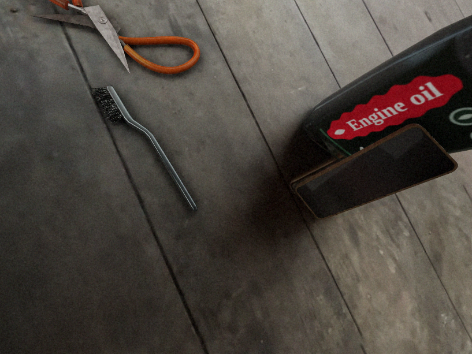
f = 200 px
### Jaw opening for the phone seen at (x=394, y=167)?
0.064 metres.

